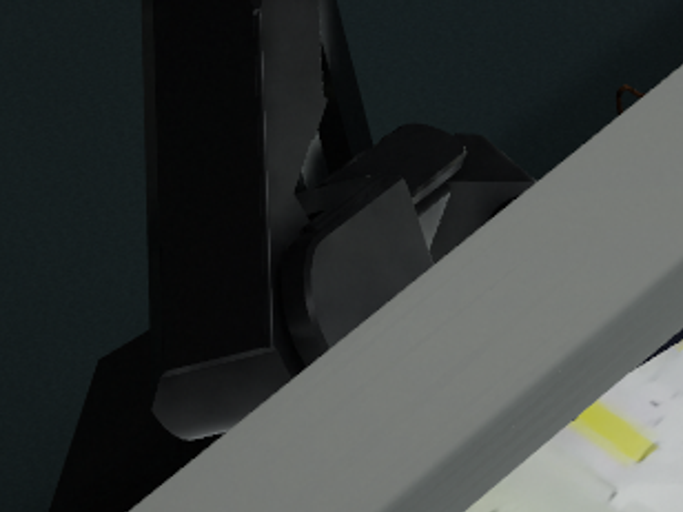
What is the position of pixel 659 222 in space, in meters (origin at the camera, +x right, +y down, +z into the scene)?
(0.108, -0.011, 1.527)

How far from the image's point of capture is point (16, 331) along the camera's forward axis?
13.290ft

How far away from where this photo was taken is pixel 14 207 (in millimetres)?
4171

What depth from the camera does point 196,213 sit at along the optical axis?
7.870ft

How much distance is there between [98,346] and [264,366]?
1.665 meters

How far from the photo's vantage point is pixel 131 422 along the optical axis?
140.74 inches

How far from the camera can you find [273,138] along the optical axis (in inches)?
94.71

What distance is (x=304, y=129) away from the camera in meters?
2.442

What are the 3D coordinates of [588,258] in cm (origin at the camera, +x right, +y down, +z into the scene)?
(8.3, 0.1, 152.1)

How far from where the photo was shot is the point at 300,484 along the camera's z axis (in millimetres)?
1471

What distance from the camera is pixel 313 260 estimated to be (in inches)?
93.27

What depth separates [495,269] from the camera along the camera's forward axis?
1.526 m

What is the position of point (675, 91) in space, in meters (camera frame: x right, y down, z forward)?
(0.116, -0.057, 1.573)
